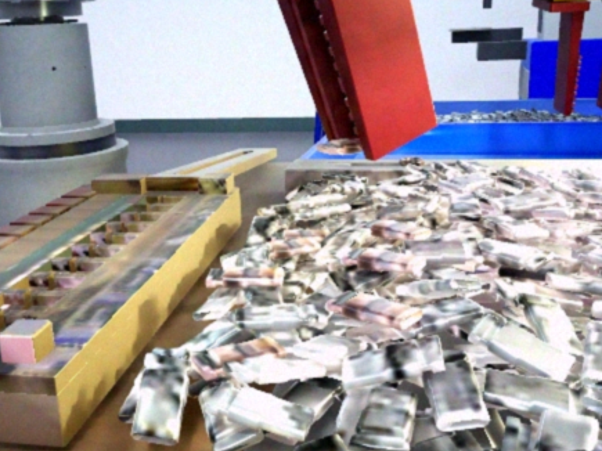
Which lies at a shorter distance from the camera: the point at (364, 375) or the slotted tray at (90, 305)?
The point at (364, 375) is in front.
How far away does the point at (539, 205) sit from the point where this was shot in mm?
The depth is 192 millimetres.
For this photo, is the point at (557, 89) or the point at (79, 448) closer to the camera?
the point at (79, 448)
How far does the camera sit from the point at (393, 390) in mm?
Somewhere near 121 millimetres.
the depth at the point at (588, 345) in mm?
131 millimetres.
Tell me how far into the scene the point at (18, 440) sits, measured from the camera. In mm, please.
About 124 millimetres from the camera.
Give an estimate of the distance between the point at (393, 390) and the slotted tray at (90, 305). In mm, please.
Somewhere around 69 millimetres.
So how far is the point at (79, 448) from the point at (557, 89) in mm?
Roughly 493 millimetres in a straight line.
